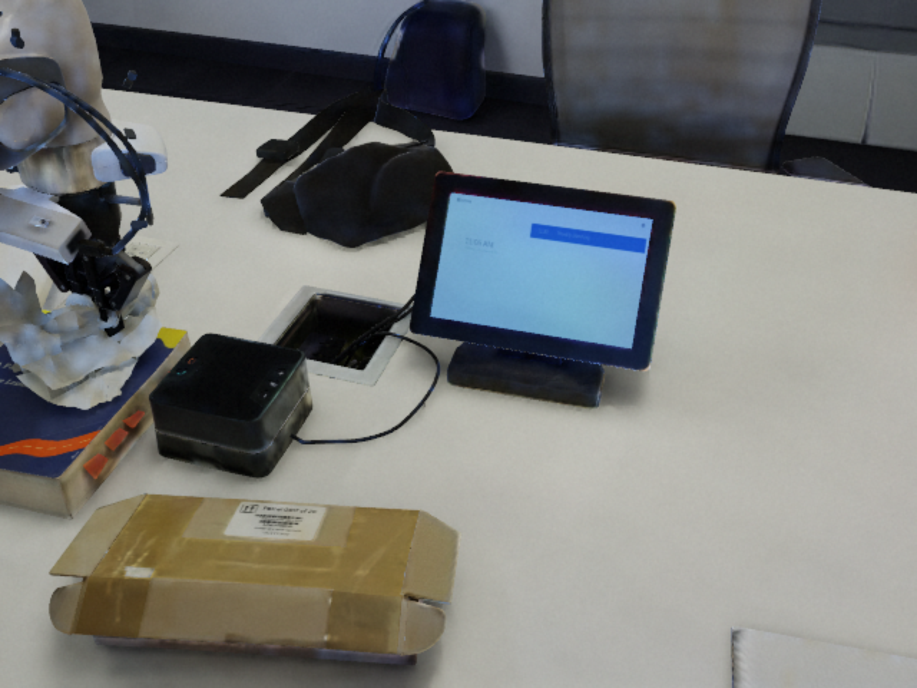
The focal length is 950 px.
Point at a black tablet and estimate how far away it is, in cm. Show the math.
Position in the image: (548, 333)
Edges: (418, 270), (659, 309)
Span in pixels = √((659 - 418)² + (309 - 270)²) = 244 px
True span ≈ 25.8 cm
Depth = focal length × true span / span in pixels = 950 × 25.8 / 244 = 100.5 cm
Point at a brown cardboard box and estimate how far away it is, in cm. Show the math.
Position in the image: (244, 569)
Edges: (54, 563), (452, 589)
Span in pixels = √((452 - 54)² + (589 - 563)²) = 399 px
True span ≈ 31.6 cm
Depth = focal length × true span / span in pixels = 950 × 31.6 / 399 = 75.2 cm
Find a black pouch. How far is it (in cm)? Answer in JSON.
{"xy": [391, 197], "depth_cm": 129.2}
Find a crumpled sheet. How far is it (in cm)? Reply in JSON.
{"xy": [75, 349], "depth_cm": 96.4}
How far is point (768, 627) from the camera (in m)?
0.788
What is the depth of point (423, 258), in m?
1.031
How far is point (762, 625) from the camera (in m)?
0.789
